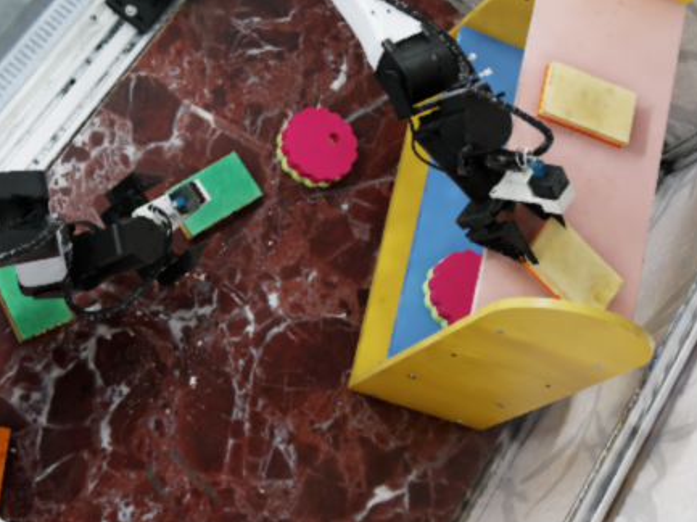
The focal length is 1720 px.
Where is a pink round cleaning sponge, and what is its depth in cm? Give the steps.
Location: (330, 144)
Opposite edges: (289, 120), (344, 174)
Size in the image = √((344 - 289)² + (174 - 120)²) = 77 px
True size ≈ 10.4 cm
Distance from the camera = focal length × true size / size in the image = 1720 × 10.4 / 77 = 232.3 cm
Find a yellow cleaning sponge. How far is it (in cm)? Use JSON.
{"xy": [562, 252], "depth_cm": 196.8}
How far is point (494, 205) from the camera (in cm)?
190.3
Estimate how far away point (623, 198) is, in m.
2.066
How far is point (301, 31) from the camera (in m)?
2.418
